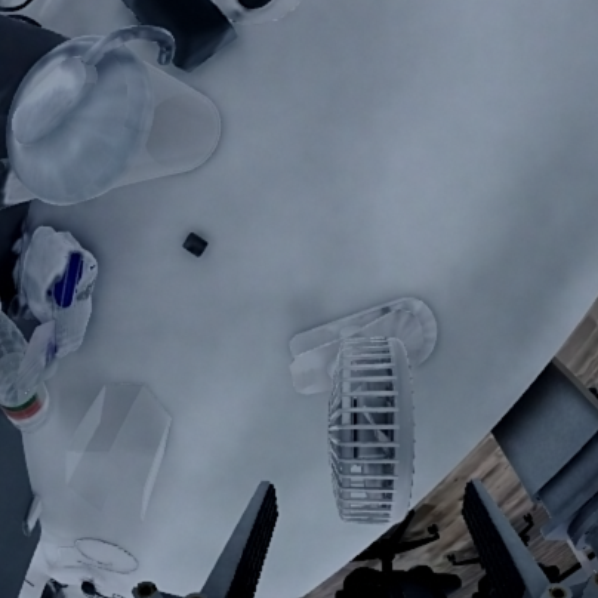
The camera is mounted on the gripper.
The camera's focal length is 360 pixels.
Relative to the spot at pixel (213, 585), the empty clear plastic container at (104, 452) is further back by 0.174 m.
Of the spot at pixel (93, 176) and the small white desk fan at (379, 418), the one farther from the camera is the small white desk fan at (379, 418).
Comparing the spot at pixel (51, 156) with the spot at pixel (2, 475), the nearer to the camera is the spot at pixel (51, 156).
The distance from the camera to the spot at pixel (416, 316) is 0.320 m.
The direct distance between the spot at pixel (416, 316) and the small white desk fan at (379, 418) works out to 0.134 m.
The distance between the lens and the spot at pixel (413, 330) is 0.316 m.
